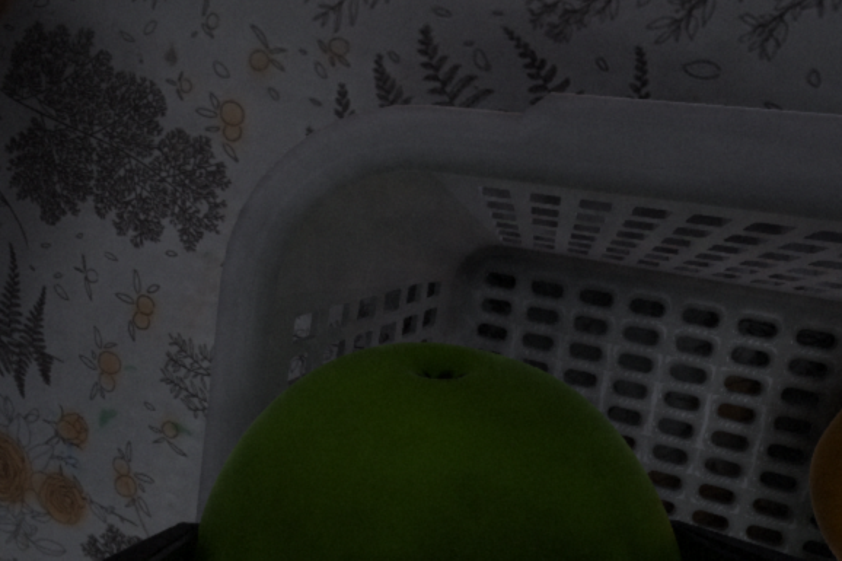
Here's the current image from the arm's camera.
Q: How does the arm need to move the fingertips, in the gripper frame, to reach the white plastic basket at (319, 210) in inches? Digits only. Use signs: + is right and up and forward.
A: (-1, 1, 2)
